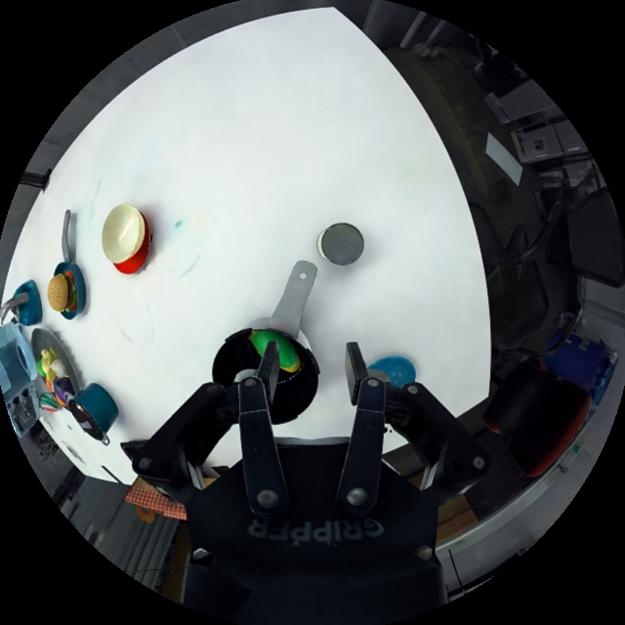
Give me the range from the camera to the small can at (348, 240). Use a full sentence.

The estimated depth of the small can at (348, 240) from the camera is 207 mm.

Depth estimate for the dark grey pan at (70, 370), please. Use a full sentence.

From the viewpoint of this photo, the dark grey pan at (70, 370) is 276 mm away.

How far is the blue pot at (94, 405) from me, looking through this camera? Use a full sentence.

The camera is separated from the blue pot at (94, 405) by 262 mm.

closest to cam between the black chair at (526, 407) and the cream bowl at (120, 246)? Use a full sentence.

Checking the black chair at (526, 407) against the cream bowl at (120, 246), the one with less depth is the cream bowl.

what depth is the blue frying pan at (82, 297) at
Use a full sentence.

By my estimate, the blue frying pan at (82, 297) is 245 mm from the camera.

